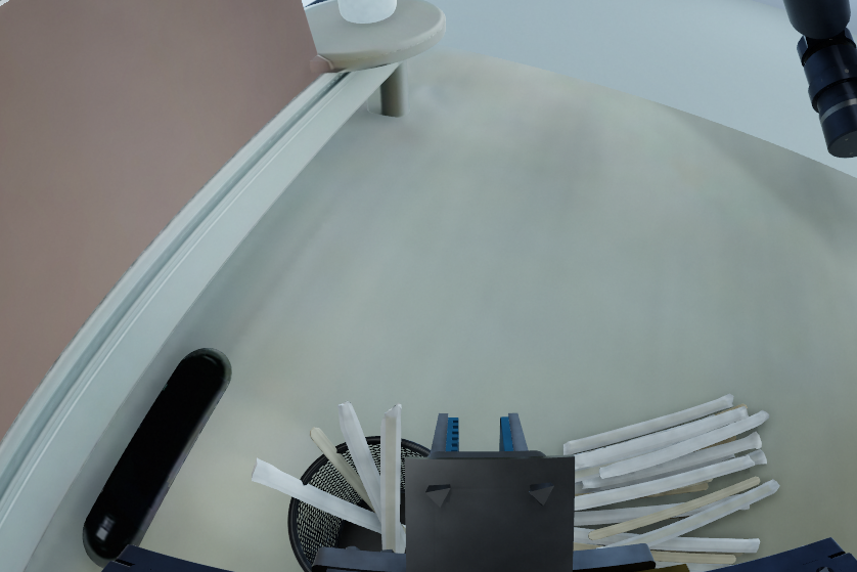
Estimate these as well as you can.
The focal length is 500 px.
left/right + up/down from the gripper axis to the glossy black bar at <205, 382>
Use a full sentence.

The sideways and vertical offset from the gripper's axis to the glossy black bar at <205, 382> is 8.7 inches to the left and 2.9 inches down.

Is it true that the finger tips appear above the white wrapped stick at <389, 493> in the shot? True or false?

True.

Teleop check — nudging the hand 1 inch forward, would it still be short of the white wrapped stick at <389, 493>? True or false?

true

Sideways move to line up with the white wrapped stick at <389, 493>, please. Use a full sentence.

To be in line with the white wrapped stick at <389, 493>, the fingertips should slide 1.8 inches to the left.

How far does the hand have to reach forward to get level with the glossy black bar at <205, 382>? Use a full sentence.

The remaining forward travel before the fingers are even with the glossy black bar at <205, 382> is 6.9 inches.

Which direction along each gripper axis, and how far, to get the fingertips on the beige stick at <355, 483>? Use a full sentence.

Using the gripper's own axes, the move from the fingertips to the beige stick at <355, 483> is 2.5 inches to the left, 2.6 inches down and 2.1 inches forward.

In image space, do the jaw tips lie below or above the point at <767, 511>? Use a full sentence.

In the frame, the jaw tips are above the point at <767, 511>.

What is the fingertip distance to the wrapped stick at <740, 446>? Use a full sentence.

The wrapped stick at <740, 446> lies roughly 10.4 inches from the fingertips.

